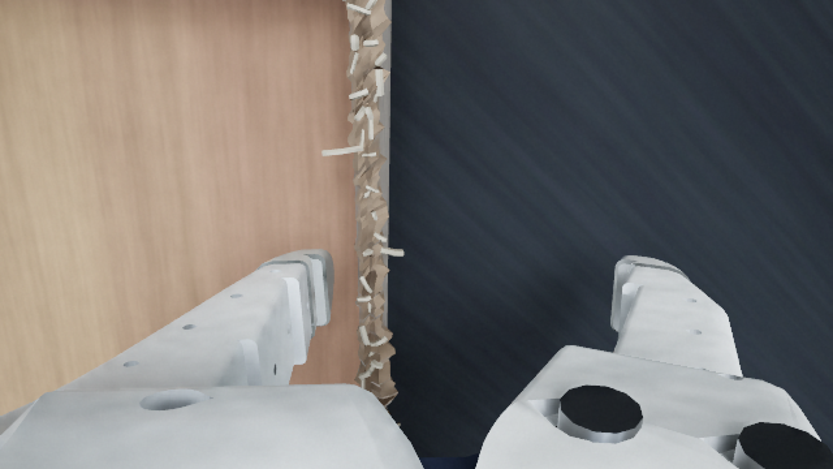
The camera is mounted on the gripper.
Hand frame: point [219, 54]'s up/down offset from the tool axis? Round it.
Looks like 3 centimetres up.
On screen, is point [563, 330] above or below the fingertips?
In the image, point [563, 330] is below the fingertips.
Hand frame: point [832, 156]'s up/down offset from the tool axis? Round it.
Looks like 1 centimetre up.
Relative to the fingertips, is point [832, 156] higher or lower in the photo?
Point [832, 156] is higher in the photo.
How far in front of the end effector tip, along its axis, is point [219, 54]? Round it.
2 centimetres.
